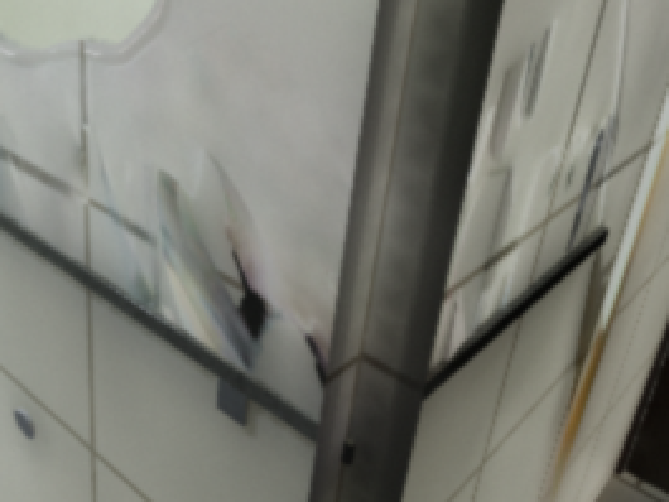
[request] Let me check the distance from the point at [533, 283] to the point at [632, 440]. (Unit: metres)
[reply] 1.17
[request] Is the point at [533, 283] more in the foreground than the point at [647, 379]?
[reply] Yes.
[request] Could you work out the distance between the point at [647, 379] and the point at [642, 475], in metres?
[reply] 0.25
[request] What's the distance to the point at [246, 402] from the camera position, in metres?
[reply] 0.58
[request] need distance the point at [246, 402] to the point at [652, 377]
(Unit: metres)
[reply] 1.32
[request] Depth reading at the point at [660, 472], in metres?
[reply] 1.78
